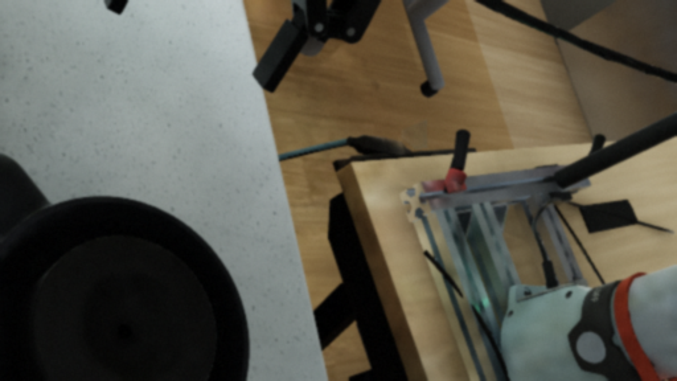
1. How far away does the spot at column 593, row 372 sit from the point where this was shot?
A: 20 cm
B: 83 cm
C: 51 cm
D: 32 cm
B
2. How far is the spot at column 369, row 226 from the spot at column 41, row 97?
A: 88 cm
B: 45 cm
B
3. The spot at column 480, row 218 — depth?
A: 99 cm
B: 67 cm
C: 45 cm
A
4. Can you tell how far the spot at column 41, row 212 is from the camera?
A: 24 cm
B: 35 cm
B
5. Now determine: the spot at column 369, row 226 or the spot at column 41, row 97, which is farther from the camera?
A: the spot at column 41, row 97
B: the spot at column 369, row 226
B
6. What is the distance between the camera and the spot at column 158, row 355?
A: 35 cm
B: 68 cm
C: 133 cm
A
